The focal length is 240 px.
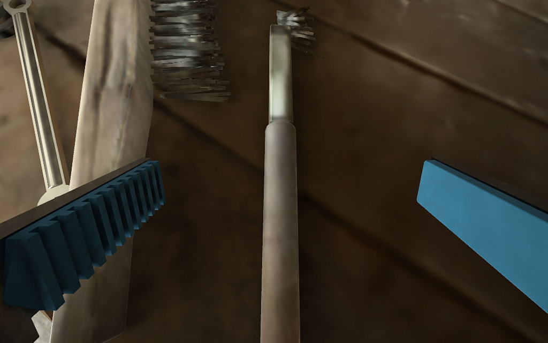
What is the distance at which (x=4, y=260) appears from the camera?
41 mm

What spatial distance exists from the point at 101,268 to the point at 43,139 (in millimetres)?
86

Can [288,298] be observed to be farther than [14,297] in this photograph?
Yes

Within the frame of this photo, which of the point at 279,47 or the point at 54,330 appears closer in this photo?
the point at 54,330

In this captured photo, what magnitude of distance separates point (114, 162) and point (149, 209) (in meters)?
0.045

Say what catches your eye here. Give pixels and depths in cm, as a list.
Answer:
- small round brush (286, 241): 10.2 cm
- silver combination wrench (61, 174): 12.6 cm
- wooden wire brush (111, 99): 11.8 cm

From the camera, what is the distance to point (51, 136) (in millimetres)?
132

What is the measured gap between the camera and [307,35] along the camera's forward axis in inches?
5.89

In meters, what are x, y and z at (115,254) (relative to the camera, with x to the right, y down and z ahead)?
(-0.069, 0.036, 0.105)

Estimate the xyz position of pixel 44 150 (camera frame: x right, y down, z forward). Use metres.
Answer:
(-0.122, -0.011, 0.129)

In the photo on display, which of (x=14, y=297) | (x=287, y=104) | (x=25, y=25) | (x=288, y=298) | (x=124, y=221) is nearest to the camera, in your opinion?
(x=14, y=297)

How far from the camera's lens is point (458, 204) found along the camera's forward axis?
0.218 feet

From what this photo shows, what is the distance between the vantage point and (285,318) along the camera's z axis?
0.306 ft

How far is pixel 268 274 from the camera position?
0.100 meters

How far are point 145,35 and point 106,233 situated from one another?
135mm

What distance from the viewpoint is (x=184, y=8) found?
5.47 inches

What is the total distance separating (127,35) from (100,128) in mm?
56

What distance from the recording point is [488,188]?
5.8 centimetres
